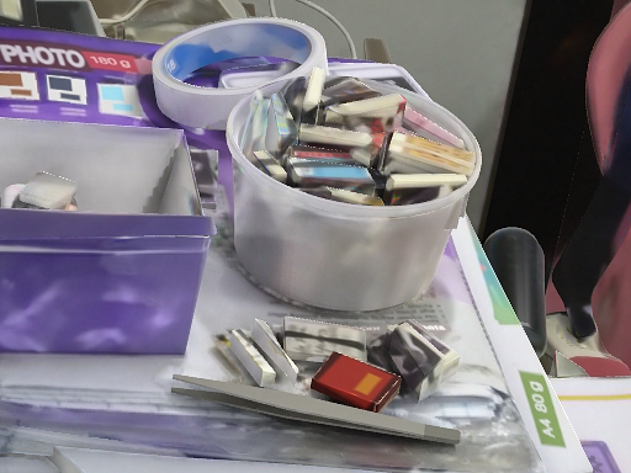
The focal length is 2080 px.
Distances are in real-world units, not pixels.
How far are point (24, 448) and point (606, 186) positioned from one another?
3.459 ft

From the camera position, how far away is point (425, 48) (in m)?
2.235

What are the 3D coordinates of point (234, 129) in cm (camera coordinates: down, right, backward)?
(-4.8, -3.6, -93.2)

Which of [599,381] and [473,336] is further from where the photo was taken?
[599,381]

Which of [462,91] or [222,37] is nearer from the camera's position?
[222,37]

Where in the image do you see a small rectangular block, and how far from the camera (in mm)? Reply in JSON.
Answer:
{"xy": [420, 357], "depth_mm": 881}

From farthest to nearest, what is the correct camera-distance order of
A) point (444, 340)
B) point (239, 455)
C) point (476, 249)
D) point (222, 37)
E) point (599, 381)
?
point (599, 381)
point (222, 37)
point (476, 249)
point (444, 340)
point (239, 455)

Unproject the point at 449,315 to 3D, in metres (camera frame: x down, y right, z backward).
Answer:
(0.036, 0.060, -0.939)

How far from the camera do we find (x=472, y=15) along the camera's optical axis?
87.44 inches

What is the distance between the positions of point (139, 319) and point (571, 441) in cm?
19.1

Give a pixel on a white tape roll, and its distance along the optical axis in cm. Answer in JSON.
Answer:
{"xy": [189, 49], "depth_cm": 107.9}

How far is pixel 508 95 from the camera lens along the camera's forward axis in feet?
7.475

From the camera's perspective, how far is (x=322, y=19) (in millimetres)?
2194

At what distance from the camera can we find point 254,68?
3.516ft

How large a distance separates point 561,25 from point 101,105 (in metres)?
1.243

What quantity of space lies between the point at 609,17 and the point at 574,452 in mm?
1398

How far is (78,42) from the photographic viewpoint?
1095 mm

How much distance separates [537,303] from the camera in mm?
1248

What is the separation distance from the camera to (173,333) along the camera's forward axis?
87.4 centimetres
